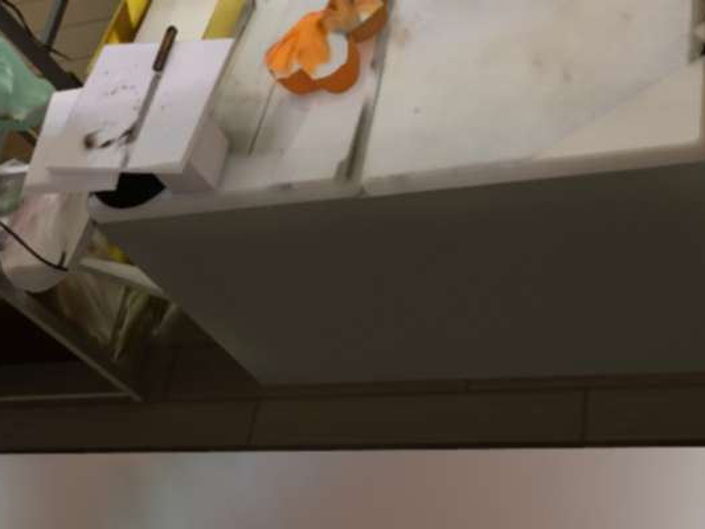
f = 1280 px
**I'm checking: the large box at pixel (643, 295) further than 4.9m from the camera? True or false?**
False.

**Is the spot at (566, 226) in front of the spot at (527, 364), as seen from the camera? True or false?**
True.

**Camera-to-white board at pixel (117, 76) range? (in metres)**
About 2.38m.

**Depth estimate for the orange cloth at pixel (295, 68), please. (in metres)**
About 2.32m.

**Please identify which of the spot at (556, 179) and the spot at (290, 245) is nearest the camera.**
The spot at (556, 179).

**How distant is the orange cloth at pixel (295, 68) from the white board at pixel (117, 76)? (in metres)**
About 0.34m.

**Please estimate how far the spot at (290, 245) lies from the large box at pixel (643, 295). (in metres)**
About 0.66m.

